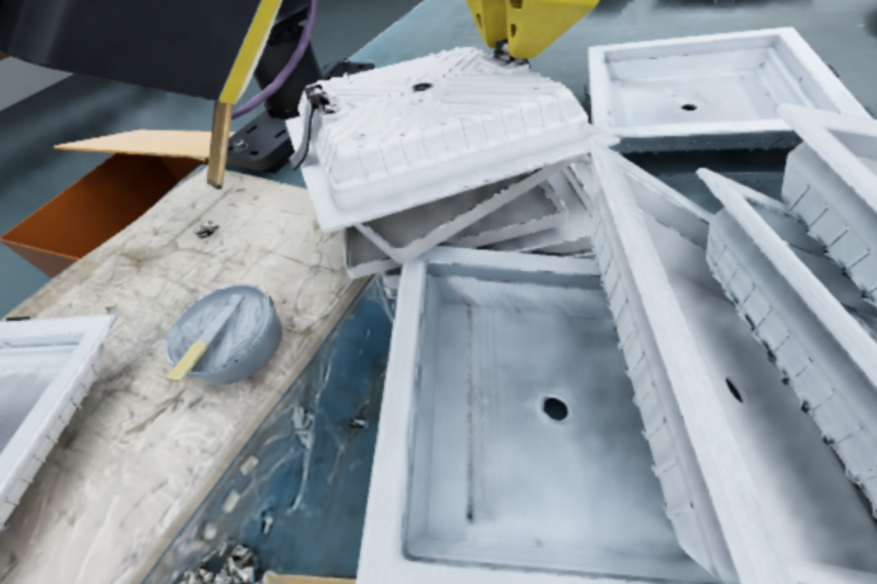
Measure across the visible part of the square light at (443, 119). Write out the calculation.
True size ≈ 13.9 cm
Opposite edges: (291, 166), (560, 84)
Apparent size = √((560 - 291)² + (166 - 84)²) = 281 px
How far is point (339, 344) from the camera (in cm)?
22.1
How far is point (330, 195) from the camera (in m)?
0.17
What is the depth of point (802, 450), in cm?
13.3
